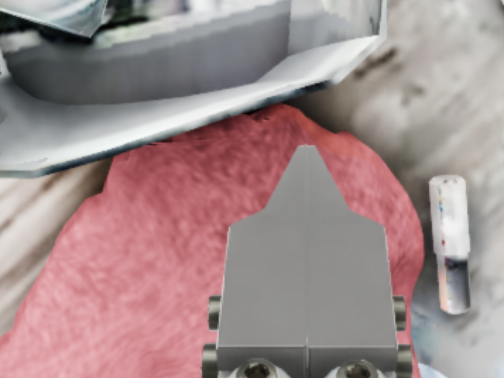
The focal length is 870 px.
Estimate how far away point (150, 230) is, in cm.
28.1
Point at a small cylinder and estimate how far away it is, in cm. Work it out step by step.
Pixel: (452, 234)
Edges: (446, 174), (456, 314)
Size in the image = sqrt((456 - 446)^2 + (314 - 174)^2) = 140 px
True size ≈ 5.0 cm
Depth = focal length * true size / size in the image = 870 * 5.0 / 140 = 31.1 cm
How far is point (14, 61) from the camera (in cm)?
28.8
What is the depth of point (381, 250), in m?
0.134
